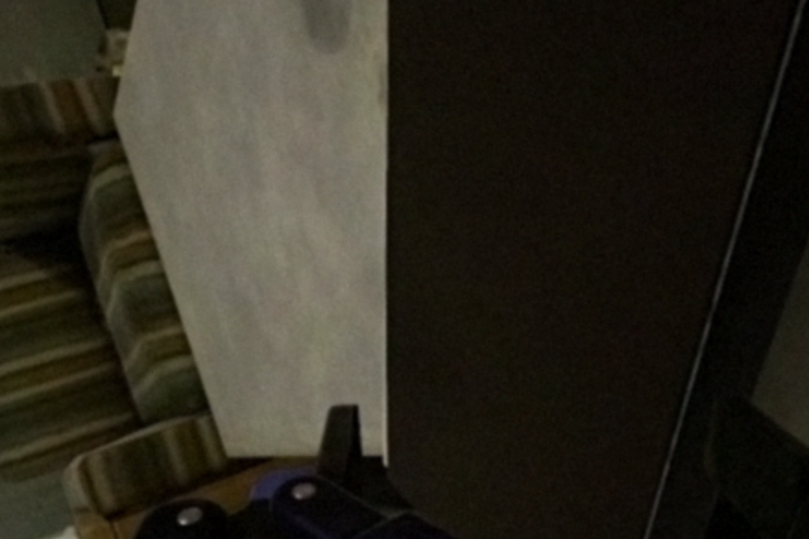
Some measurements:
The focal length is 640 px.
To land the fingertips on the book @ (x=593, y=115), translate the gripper two centimetres right, seven centimetres up and two centimetres forward.
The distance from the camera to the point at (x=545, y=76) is eighteen centimetres.
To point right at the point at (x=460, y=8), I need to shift one centimetre left and eleven centimetres up.
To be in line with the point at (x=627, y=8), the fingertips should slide two centimetres right.
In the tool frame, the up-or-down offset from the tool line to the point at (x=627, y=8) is ten centimetres up.
